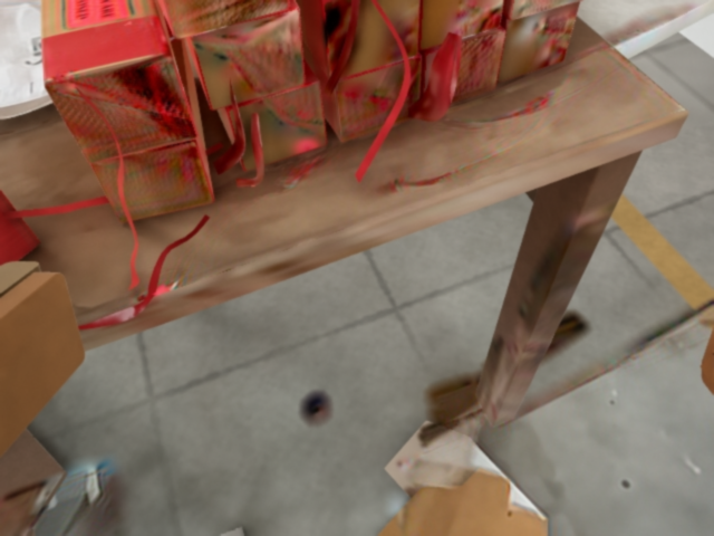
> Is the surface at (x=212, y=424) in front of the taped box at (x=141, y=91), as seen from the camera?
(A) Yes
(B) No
(B)
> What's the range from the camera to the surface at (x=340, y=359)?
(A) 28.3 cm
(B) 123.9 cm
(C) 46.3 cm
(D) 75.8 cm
(B)
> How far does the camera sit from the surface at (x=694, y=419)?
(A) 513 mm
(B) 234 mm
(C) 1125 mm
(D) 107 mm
(C)
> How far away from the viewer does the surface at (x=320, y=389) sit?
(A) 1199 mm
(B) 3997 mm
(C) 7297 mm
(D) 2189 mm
(A)
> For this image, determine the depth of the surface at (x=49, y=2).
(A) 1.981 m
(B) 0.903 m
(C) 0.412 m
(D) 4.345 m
(C)
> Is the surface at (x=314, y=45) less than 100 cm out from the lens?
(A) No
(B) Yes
(B)
